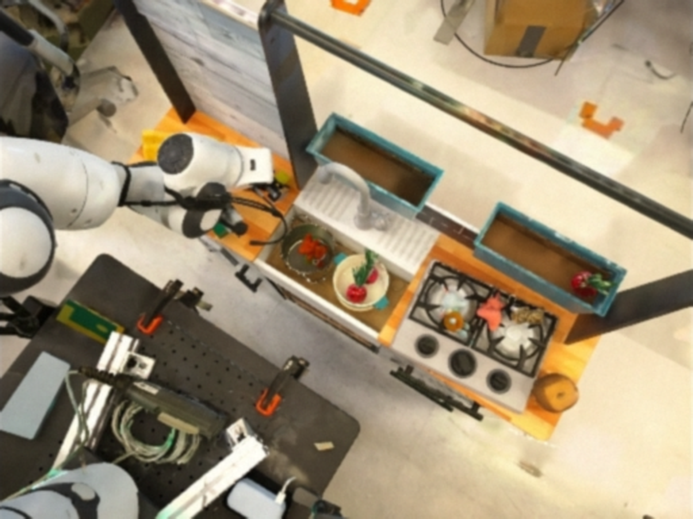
distance from camera to the light blue-grey block located at column 20, row 411:
85.7cm.
line length the teal planter located at column 340, row 141 to the metal pot located at column 287, row 254:
31.7cm.
the gray faucet located at column 348, row 173/the spot at column 474, row 50 closer to camera:
The gray faucet located at column 348, row 173.
the teal planter located at column 340, row 141 range from camera:
101.5cm.
which nearer the metal pot located at column 287, row 254 vs the spot at column 6, row 383:
The spot at column 6, row 383.
the spot at column 397, row 65 depth (from camera):
188.7cm.
